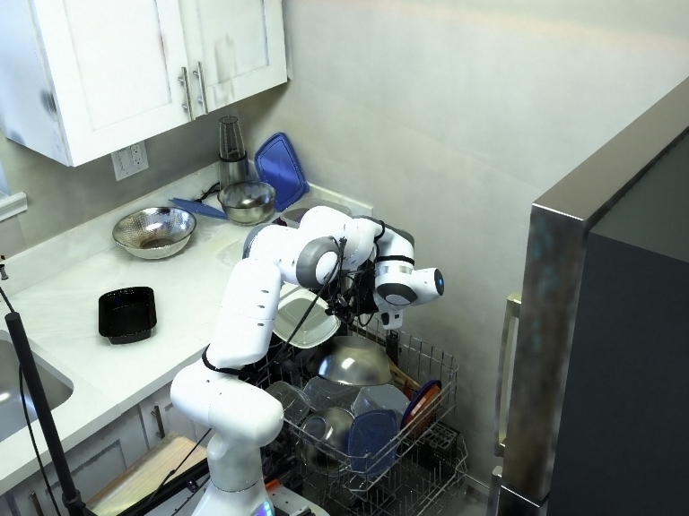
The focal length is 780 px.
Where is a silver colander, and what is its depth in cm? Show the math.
Position in the image: (133, 232)
Opposite edges: (112, 233), (191, 233)
Size in the image = 191 - 112 = 79 px
Physical size ≈ 25.2 cm
Depth = focal length · physical size / size in the image = 780 · 25.2 / 79 = 248.8 cm
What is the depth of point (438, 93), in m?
2.091
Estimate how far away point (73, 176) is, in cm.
234.6
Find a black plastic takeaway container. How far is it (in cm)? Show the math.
Position in the image: (137, 312)
Opposite edges: (98, 318), (155, 312)
Size in the image = √((155 - 98)² + (318 - 312)²) = 57 px
Physical size ≈ 15.5 cm
Depth = focal length · physical size / size in the image = 780 · 15.5 / 57 = 212.1 cm
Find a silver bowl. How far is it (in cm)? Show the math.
Position in the image: (361, 366)
Opposite edges: (314, 357), (389, 364)
Size in the image = √((389 - 314)² + (364 - 357)²) = 75 px
Physical size ≈ 23.5 cm
Depth = focal length · physical size / size in the image = 780 · 23.5 / 75 = 244.4 cm
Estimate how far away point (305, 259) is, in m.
1.497
